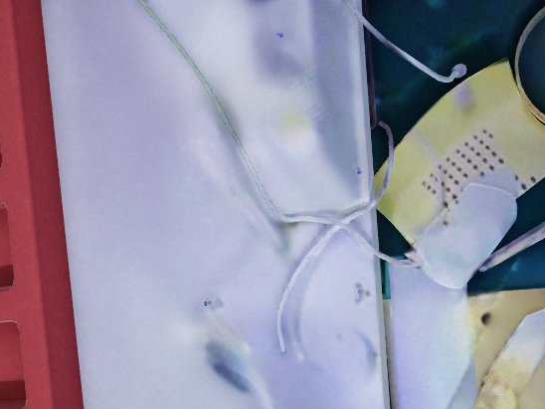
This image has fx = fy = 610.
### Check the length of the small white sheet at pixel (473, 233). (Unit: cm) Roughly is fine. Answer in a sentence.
Lengthwise, the small white sheet at pixel (473, 233) comes in at around 7 cm.

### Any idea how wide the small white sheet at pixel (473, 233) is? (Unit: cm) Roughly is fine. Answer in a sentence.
Side to side, the width of the small white sheet at pixel (473, 233) is about 4 cm.

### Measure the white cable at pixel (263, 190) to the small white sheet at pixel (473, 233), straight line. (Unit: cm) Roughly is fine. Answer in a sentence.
The vector from the white cable at pixel (263, 190) to the small white sheet at pixel (473, 233) has a length of 14 cm.

